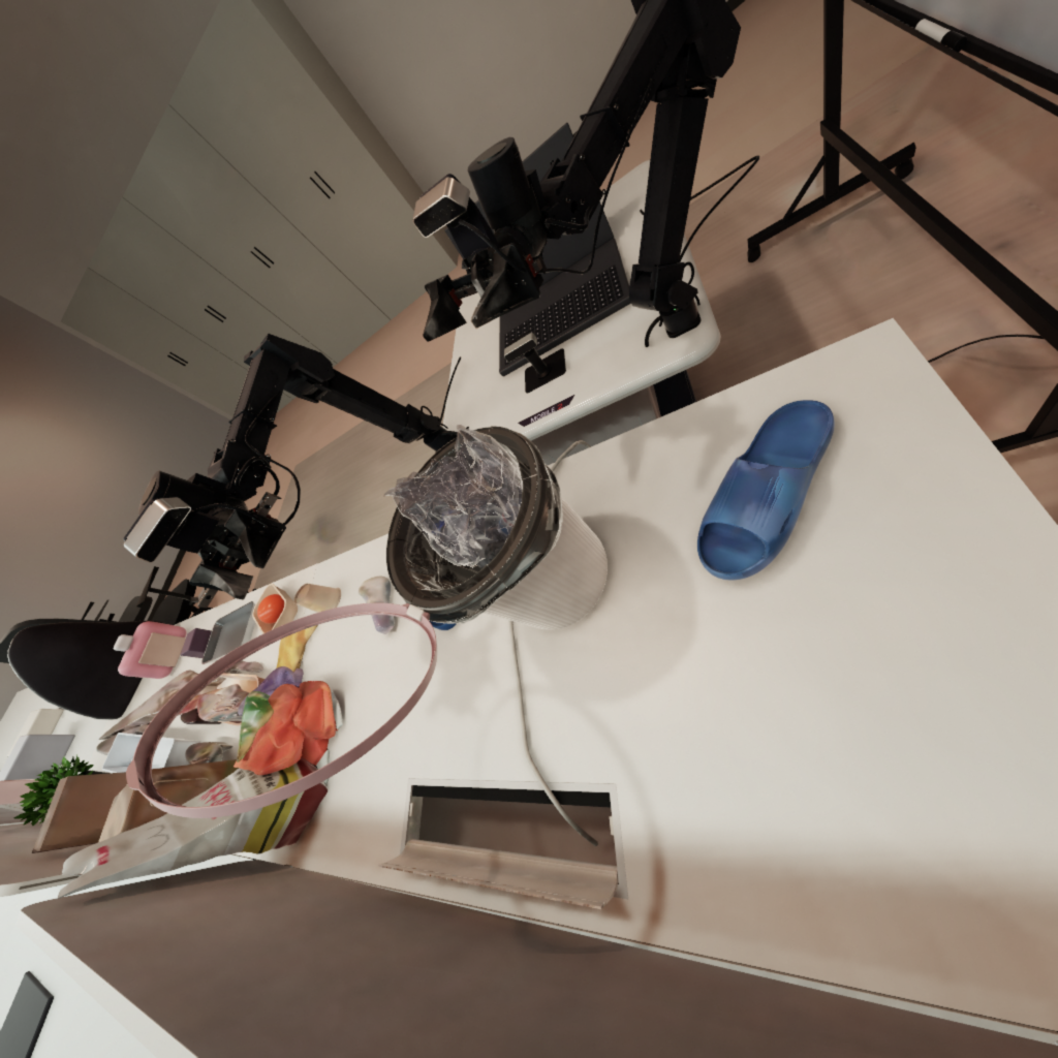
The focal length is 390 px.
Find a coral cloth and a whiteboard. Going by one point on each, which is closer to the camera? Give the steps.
Coral cloth: at (298, 720), depth ≈ 80.9 cm
Whiteboard: at (904, 194), depth ≈ 102.5 cm
Comparison: 80.9 < 102.5
Closer: coral cloth
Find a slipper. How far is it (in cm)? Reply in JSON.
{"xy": [776, 495], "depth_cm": 46.2}
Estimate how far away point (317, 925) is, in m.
0.479
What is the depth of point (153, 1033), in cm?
30.6
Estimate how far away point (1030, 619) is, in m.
0.363
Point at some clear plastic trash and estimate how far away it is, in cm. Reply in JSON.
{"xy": [470, 515], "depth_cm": 41.9}
